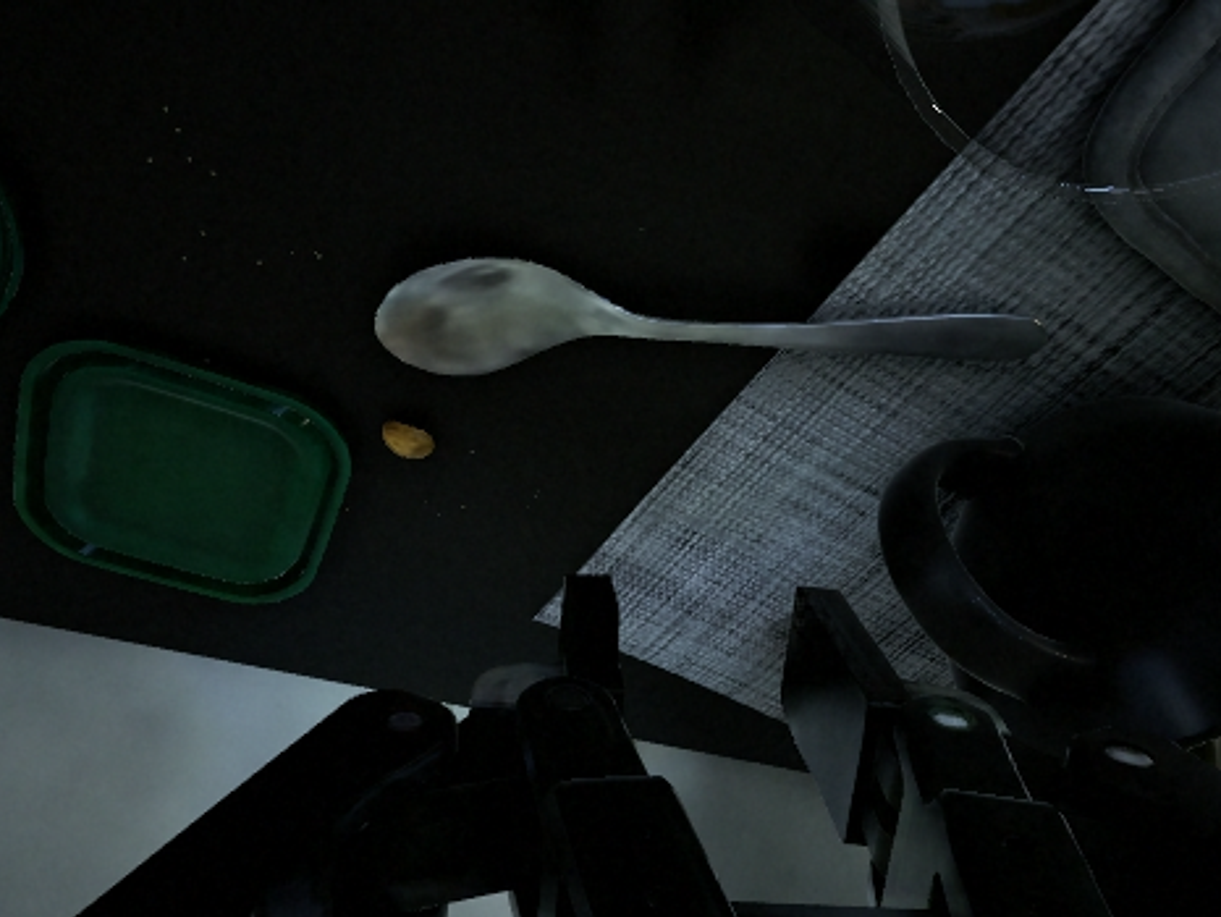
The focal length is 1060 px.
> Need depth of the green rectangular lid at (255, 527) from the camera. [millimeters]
Roughly 323 mm from the viewpoint.
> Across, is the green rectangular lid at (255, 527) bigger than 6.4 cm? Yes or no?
yes
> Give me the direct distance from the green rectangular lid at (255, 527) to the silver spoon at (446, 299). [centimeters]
I'd say 10.7 cm.
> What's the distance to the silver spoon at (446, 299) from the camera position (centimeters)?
26.3 cm from the camera.
